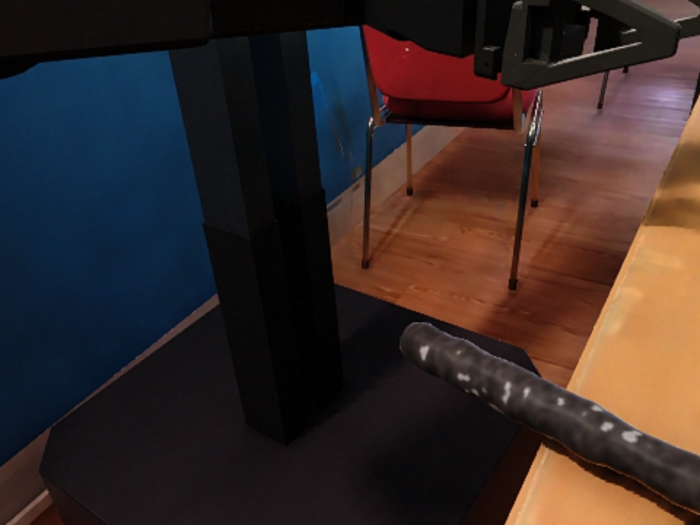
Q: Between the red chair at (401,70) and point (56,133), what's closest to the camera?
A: Point (56,133)
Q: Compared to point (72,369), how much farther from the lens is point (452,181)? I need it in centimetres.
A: 100.5 centimetres
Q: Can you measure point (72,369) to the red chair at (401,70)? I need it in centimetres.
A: 91.6 centimetres
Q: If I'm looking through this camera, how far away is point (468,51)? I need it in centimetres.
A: 40.6 centimetres
